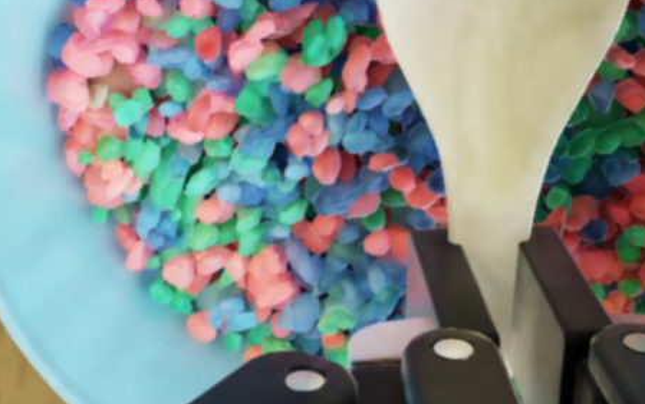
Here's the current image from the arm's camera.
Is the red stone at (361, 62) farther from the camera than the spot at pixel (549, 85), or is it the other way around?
the red stone at (361, 62)
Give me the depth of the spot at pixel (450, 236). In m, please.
0.162 m
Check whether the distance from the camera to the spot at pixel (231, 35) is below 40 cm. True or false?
true
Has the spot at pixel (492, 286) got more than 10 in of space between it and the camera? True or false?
false
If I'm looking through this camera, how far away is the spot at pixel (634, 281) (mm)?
229 mm
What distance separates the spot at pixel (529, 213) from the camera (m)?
0.160 m
